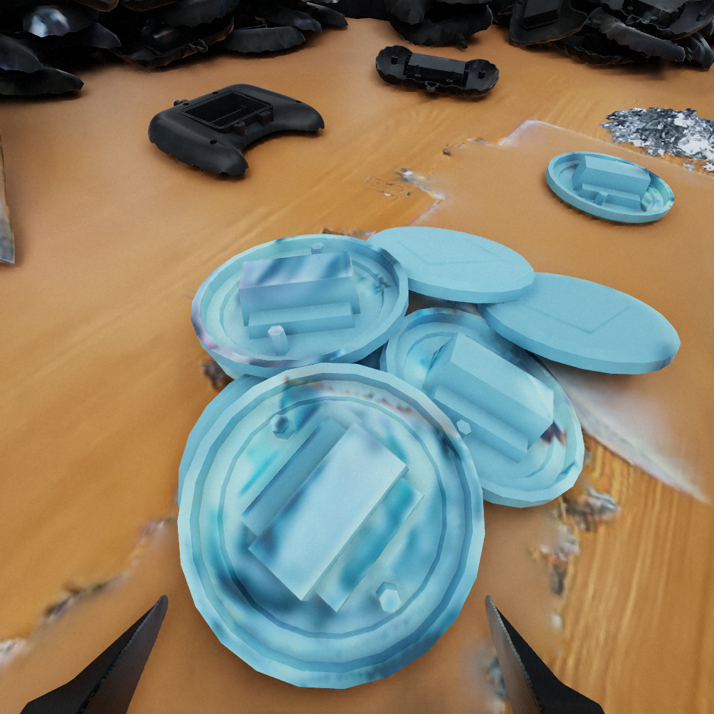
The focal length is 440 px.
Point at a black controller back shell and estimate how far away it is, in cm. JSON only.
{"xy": [199, 139], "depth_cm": 29.3}
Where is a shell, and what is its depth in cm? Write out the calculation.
Position in the image: (450, 82)
Edge pixels: (375, 62), (497, 82)
Size in the image = √((497 - 375)² + (82 - 62)²) = 124 px
Actual size ≈ 12.4 cm
Distance from the camera = focal length × actual size / size in the image = 440 × 12.4 / 124 = 44.0 cm
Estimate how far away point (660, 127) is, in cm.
39.6
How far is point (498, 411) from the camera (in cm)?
16.5
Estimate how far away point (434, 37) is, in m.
0.52
